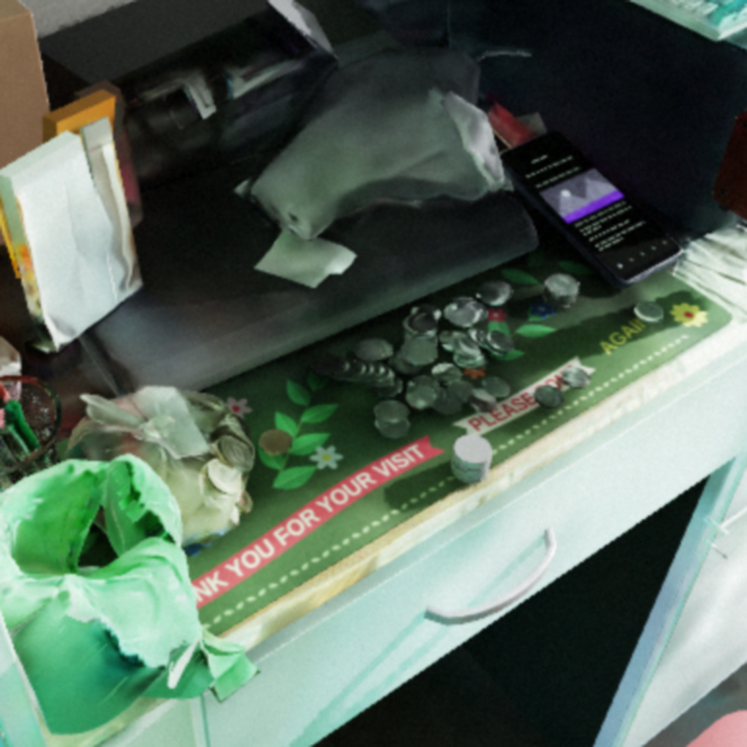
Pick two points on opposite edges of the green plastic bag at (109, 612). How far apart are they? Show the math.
Real size ≈ 13.9 cm
Edge pixels: (40, 472), (152, 698)
Apparent size = √((152 − 40)² + (698 − 472)²) = 252 px
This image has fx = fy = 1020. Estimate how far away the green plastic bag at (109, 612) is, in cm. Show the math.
Depth = focal length × real size ÷ apparent size = 1020 × 13.9 ÷ 252 = 56.3 cm
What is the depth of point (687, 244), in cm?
86.8
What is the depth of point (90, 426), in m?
0.644
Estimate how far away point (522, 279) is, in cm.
83.4
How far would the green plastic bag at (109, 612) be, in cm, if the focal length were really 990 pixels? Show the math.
Depth = focal length × real size ÷ apparent size = 990 × 13.9 ÷ 252 = 54.6 cm
